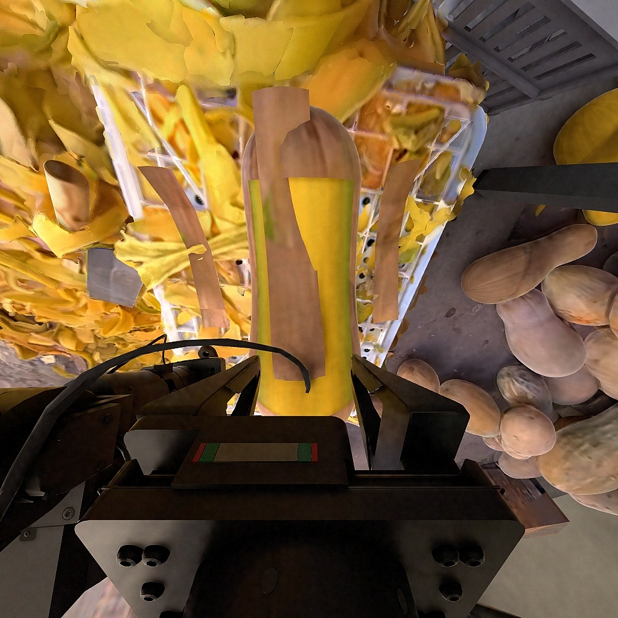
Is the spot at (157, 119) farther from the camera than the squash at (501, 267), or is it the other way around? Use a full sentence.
Of the spot at (157, 119) and the squash at (501, 267), the camera is farther from the squash at (501, 267).

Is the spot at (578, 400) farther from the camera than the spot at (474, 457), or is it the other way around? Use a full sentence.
Of the spot at (578, 400) and the spot at (474, 457), the camera is farther from the spot at (474, 457).

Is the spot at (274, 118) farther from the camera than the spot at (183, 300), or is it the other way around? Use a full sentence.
Of the spot at (274, 118) and the spot at (183, 300), the camera is farther from the spot at (183, 300).

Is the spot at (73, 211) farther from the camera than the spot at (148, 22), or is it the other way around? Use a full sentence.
Of the spot at (73, 211) and the spot at (148, 22), the camera is farther from the spot at (73, 211).

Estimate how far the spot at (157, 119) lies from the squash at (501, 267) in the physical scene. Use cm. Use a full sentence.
Between the squash at (501, 267) and the spot at (157, 119), the distance is 63.1 cm.

